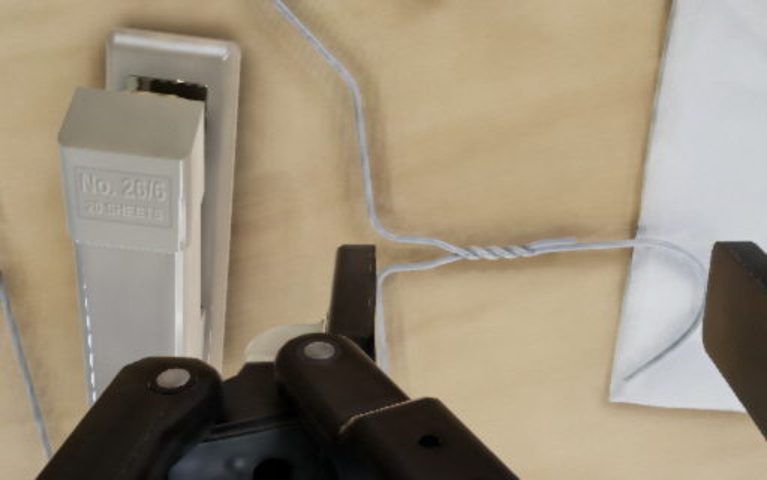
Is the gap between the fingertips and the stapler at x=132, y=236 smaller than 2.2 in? No.
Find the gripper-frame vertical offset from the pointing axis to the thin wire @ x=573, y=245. Down 1.6 in.
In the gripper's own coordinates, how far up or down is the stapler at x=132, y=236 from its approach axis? Down 0.7 in.
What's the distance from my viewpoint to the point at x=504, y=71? ~10.9 in.
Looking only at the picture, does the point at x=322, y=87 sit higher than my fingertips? Yes.
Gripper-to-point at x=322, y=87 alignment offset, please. Left 1.8 in / up 0.3 in.
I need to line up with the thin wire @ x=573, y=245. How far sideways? Right 1.3 in.
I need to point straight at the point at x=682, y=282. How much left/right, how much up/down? Right 2.8 in / down 2.2 in.
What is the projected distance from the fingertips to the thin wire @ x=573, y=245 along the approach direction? ~4.4 in.
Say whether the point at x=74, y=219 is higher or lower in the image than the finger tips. Higher.
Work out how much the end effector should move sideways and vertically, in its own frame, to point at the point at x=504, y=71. Right 0.4 in / up 0.5 in.
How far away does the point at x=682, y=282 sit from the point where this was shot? ~11.8 in.
